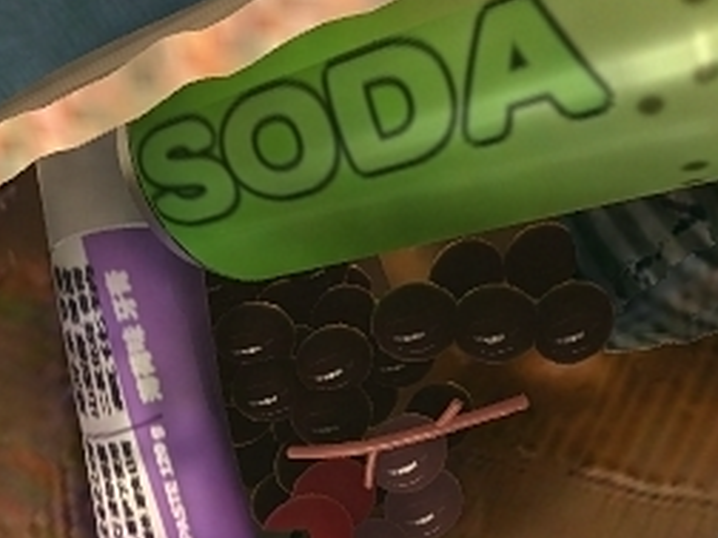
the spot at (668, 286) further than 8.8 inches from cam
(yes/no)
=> No
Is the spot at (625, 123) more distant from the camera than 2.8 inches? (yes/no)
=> Yes
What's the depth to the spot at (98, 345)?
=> ~7.2 inches
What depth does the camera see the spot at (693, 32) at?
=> ~4.0 inches
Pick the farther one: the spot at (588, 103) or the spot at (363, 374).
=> The spot at (363, 374)
